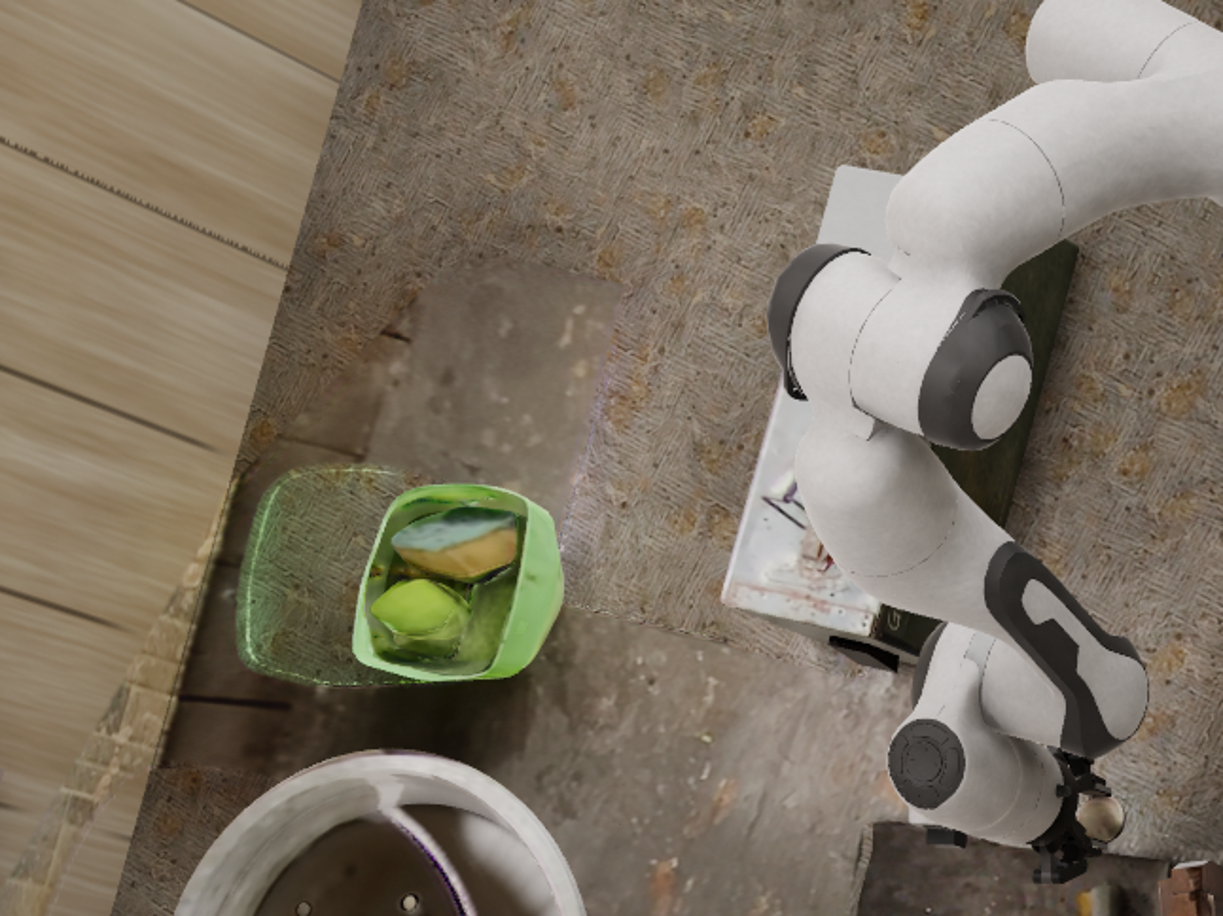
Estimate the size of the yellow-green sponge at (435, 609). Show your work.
Physical span ≈ 9.8 cm
Edge pixels: (369, 609), (471, 609)
Span in pixels = 471 − 369 = 102 px
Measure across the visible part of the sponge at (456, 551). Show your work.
Physical span ≈ 6.7 cm
Edge pixels: (452, 578), (463, 507)
Span in pixels = √((463 − 452)² + (578 − 507)²) = 72 px
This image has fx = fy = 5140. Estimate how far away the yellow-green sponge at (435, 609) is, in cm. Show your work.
Depth = focal length × physical span / span in pixels = 5140 × 9.8 / 102 = 493.8 cm
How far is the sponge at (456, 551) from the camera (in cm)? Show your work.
Depth = focal length × physical span / span in pixels = 5140 × 6.7 / 72 = 478.3 cm
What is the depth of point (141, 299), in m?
4.790
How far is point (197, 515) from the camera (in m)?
4.929
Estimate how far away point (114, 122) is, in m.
4.706
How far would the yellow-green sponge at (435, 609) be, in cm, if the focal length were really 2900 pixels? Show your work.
Depth = focal length × physical span / span in pixels = 2900 × 9.8 / 102 = 278.6 cm
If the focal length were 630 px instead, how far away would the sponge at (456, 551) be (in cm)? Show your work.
Depth = focal length × physical span / span in pixels = 630 × 6.7 / 72 = 58.6 cm
